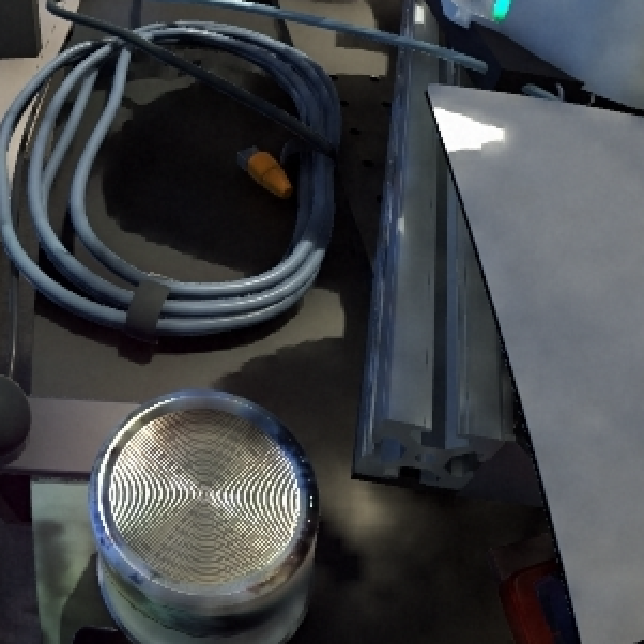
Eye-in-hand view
Prompt: Is the round metal can at (238,495) or the cable coil at (234,307) the nearer one?
Response: round metal can

Prompt: Which is at a greater distance from the camera, the spot at pixel (247,123) or the spot at pixel (467,478)?
Response: spot at pixel (247,123)

Prompt: Estimate how far from the lens the spot at pixel (161,362) is. Give it in centimeters. Round it. Just the number.
Response: 24

Prompt: The cable coil at (234,307) from the round metal can at (238,495), distance, in centimeters? Round it. Just the number.
Response: 11

Prompt: The spot at pixel (580,495) closer than the spot at pixel (414,583)?
Response: yep

